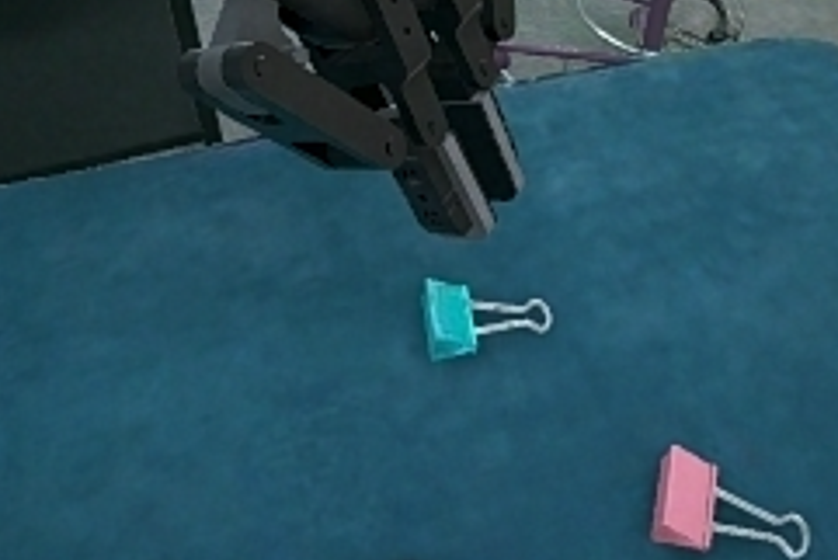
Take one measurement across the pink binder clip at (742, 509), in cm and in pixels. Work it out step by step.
Physical span ≈ 5.8 cm
Edges: (657, 491), (806, 523)
Apparent span = √((806 − 657)² + (523 − 491)²) = 152 px
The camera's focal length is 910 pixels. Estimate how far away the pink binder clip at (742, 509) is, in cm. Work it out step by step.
Distance = focal length × physical span ÷ apparent span = 910 × 5.8 ÷ 152 = 34.7 cm
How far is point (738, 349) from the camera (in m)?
0.39
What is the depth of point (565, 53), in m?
1.55
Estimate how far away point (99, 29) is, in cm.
109.8
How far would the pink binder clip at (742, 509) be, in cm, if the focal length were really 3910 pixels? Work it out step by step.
Distance = focal length × physical span ÷ apparent span = 3910 × 5.8 ÷ 152 = 149.2 cm
